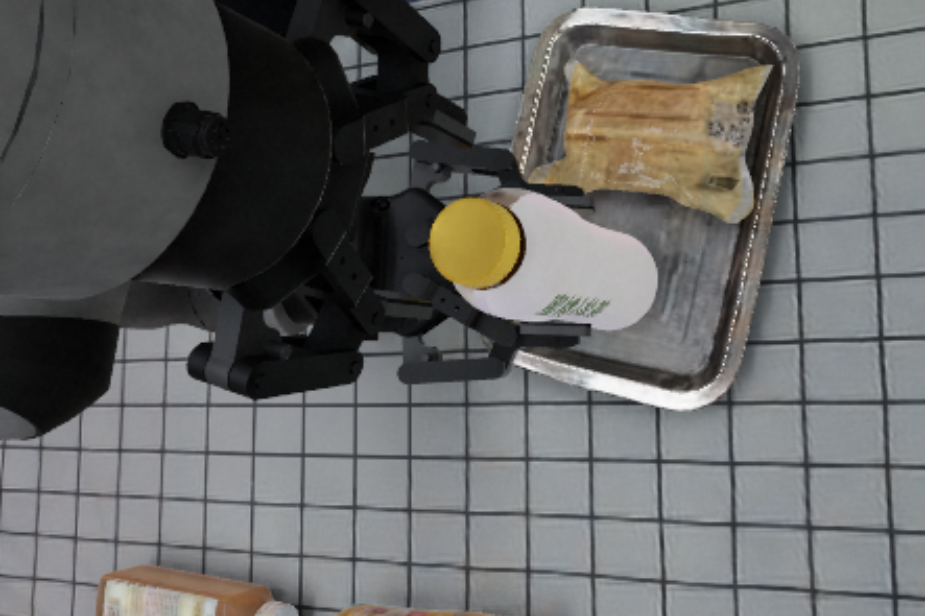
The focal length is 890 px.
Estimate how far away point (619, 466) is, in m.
0.60
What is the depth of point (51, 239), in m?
0.17
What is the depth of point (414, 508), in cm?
65.4
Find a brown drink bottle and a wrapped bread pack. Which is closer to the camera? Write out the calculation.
Brown drink bottle: pixel (161, 602), depth ≈ 66.6 cm
Wrapped bread pack: pixel (677, 145), depth ≈ 56.9 cm
Depths: 56.9 < 66.6
Closer: wrapped bread pack
